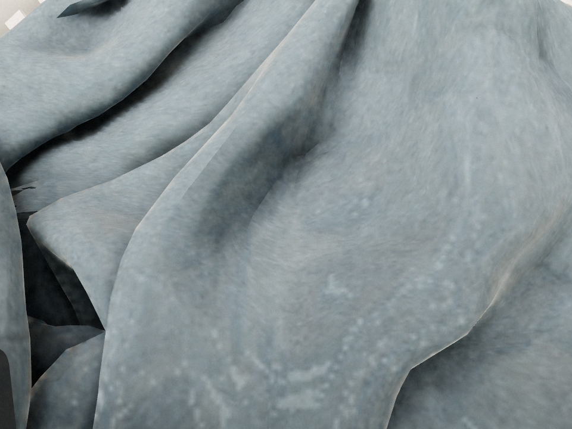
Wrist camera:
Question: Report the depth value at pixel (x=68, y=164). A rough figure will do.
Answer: Looks like 16cm.

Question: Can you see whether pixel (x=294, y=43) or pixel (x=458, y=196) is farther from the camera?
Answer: It would be pixel (x=294, y=43).

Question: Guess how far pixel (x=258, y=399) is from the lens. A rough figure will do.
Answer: Close to 10cm.

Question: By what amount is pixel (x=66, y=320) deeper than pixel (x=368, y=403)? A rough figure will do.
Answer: Roughly 6cm farther from the camera.

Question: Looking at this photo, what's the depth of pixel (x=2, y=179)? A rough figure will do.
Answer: Depth: 13cm.

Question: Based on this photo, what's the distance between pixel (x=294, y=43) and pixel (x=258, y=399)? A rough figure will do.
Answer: Best guess: 8cm.

